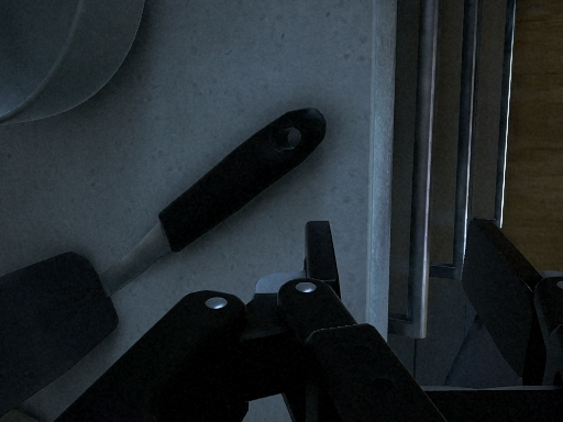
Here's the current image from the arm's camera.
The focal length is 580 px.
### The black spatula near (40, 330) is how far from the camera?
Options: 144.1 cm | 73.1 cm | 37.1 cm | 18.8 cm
37.1 cm

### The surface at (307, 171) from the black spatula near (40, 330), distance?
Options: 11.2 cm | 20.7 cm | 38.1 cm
20.7 cm

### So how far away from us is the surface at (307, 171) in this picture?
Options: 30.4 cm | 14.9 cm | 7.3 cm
30.4 cm

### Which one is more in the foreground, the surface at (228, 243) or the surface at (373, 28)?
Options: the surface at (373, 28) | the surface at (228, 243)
the surface at (373, 28)

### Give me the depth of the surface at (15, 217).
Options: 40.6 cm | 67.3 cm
40.6 cm

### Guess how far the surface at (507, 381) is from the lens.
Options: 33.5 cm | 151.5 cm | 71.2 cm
71.2 cm

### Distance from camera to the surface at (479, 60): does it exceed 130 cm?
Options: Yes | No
No

